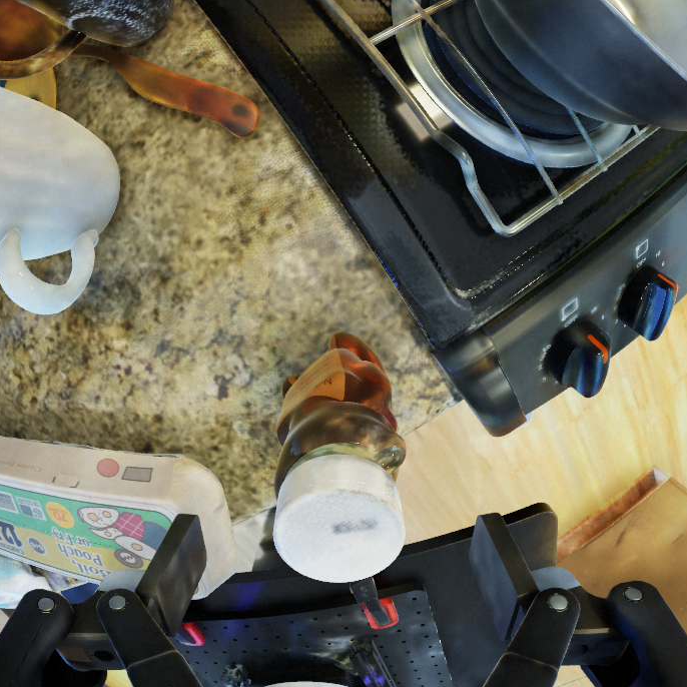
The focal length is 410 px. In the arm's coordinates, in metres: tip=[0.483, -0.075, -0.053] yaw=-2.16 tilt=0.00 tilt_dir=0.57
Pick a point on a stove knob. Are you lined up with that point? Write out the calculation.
Stove knob: at (579, 346)
Where the gripper would land: (337, 500)
Offset right in the picture ≈ 0.157 m
Offset up in the picture ≈ 0.030 m
Picture right, in the arm's axes = (cos(yaw), sin(yaw)) = (cos(-2.16), sin(-2.16)) = (-0.556, -0.831)
Picture up, in the arm's axes = (-sin(yaw), cos(yaw)) = (0.831, -0.556)
Move = offset right × picture right + offset up × picture up = 0.157 × (-0.556, -0.831) + 0.030 × (0.831, -0.556) = (-0.062, -0.147) m
New position = tip + move = (0.483, -0.075) + (-0.062, -0.147) = (0.421, -0.222) m
Distance to move = √((-0.062)² + (-0.147)²) = 0.160 m
Lined up (within 0.02 m)? 0.160 ≥ 0.02, so no
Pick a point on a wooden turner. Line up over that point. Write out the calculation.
Wooden turner: at (245, 111)
Where the gripper would land: (337, 500)
Offset right in the picture ≈ -0.054 m
Offset up in the picture ≈ 0.172 m
Picture right, in the arm's axes = (cos(yaw), sin(yaw)) = (cos(-2.16), sin(-2.16)) = (-0.556, -0.831)
Picture up, in the arm's axes = (-sin(yaw), cos(yaw)) = (0.831, -0.556)
Move = offset right × picture right + offset up × picture up = -0.054 × (-0.556, -0.831) + 0.172 × (0.831, -0.556) = (0.173, -0.051) m
New position = tip + move = (0.483, -0.075) + (0.173, -0.051) = (0.656, -0.126) m
Distance to move = √(0.173² + (-0.051)²) = 0.180 m
Lined up to begin with (within 0.02 m)? 0.180 ≥ 0.02, so no
